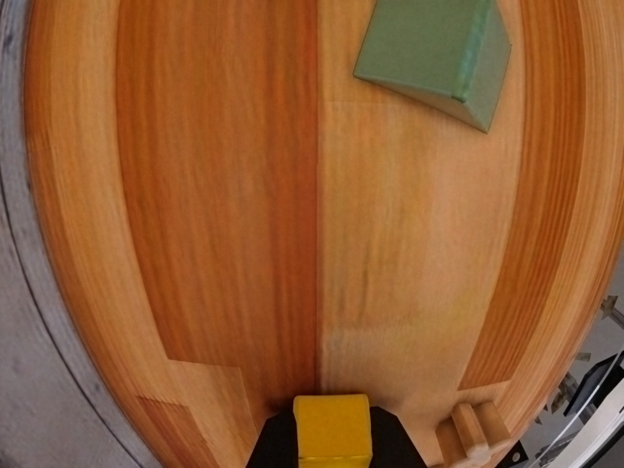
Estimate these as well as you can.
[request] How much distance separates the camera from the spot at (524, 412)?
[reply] That's 4.7in.
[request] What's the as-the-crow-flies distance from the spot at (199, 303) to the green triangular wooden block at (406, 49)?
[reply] Roughly 3.7in in a straight line.
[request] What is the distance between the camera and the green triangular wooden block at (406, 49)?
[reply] Depth: 2.2in.
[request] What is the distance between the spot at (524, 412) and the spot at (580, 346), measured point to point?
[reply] roughly 2.0in
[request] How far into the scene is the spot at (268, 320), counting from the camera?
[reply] Looks like 3.6in.
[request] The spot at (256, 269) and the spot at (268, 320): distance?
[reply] The distance is about 0.7in.
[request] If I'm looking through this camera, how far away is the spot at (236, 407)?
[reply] About 4.3in.
